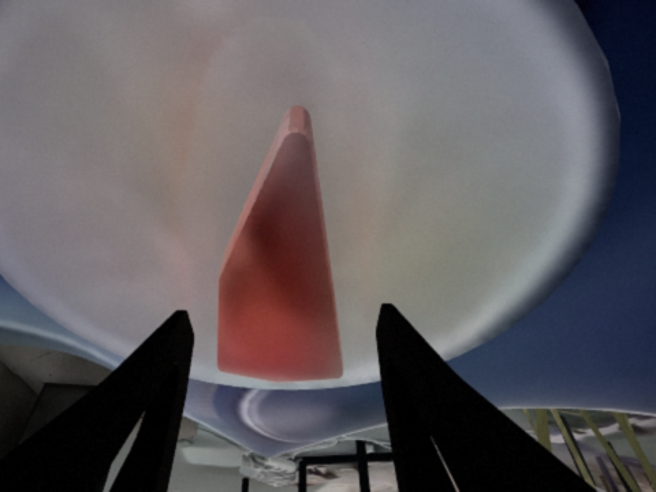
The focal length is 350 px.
3D distance between the point at (8, 104) and the red wedge seen at (275, 239) (inches) = 2.3
Euclidean distance the point at (228, 227) to the point at (431, 74) (inches) = 2.6
est. distance the point at (137, 351) to the point at (182, 334) (inches) = 0.7
the point at (268, 81) ↔ the point at (149, 86) distance (inches) = 1.0
